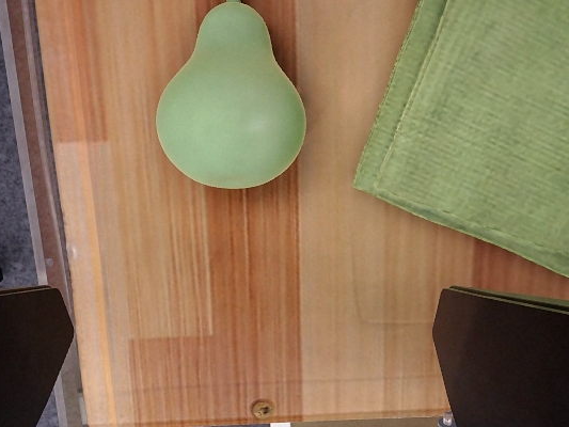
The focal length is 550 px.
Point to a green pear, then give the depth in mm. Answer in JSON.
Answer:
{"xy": [255, 121], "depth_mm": 140}

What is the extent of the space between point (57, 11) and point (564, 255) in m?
0.181

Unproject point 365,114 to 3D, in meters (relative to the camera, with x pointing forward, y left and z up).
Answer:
(0.179, -0.026, 0.032)

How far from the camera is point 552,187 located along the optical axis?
17.6 centimetres

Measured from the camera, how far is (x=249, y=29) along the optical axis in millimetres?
154

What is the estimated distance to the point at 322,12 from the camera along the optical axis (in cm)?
17.2

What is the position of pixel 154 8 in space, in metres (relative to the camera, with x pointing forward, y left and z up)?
(0.171, 0.040, 0.063)

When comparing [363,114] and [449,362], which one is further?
[363,114]

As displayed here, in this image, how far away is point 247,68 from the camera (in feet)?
0.468

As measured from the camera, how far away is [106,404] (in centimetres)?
20.2

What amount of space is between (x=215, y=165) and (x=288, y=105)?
25 mm

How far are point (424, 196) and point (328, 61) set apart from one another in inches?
2.08

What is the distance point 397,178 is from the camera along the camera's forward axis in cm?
17.4

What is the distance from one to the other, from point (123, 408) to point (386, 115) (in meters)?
0.139

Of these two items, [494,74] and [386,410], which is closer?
[494,74]

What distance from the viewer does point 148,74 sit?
6.92 inches

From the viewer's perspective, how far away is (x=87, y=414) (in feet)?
0.666

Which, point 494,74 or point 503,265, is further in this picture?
point 503,265
